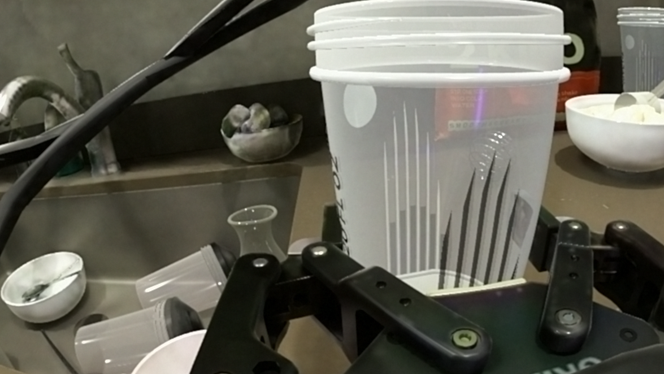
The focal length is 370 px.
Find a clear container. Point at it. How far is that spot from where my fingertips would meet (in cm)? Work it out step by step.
Where the fingertips would meet: at (424, 208), depth ≈ 16.9 cm
Clear container: at (428, 210), depth ≈ 10.0 cm
Ahead = object depth − fingertip depth = 10.0 − 16.9 = -6.9 cm
Right of the fingertips ≈ -1.1 cm
Down from the fingertips ≈ -1.3 cm
Straight-line distance = √(ahead² + right² + down²) = √((-6.9)² + (-1.1)² + (-1.3)²) = 7.1 cm
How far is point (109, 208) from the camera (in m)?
0.50
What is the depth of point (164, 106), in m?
0.61
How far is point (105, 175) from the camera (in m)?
0.52
